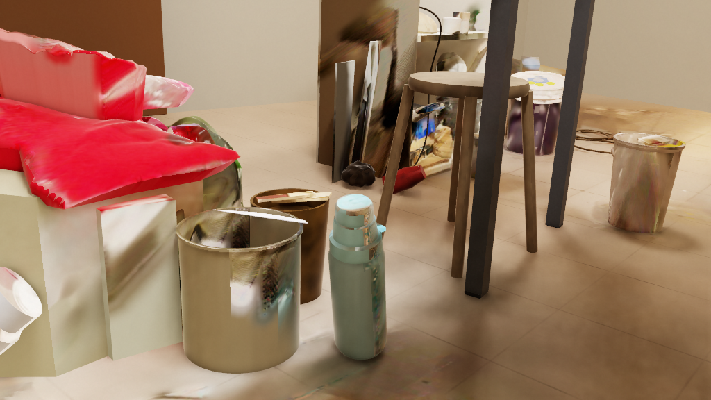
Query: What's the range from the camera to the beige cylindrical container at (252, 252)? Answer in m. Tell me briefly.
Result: Around 1.11 meters.
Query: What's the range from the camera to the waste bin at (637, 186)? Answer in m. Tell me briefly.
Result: Around 1.93 meters.
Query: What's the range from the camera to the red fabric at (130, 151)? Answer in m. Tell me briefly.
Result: Around 1.16 meters.
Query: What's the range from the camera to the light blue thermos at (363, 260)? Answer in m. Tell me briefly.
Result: Around 1.13 meters.
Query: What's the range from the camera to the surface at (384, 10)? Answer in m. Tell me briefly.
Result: Around 2.28 meters.
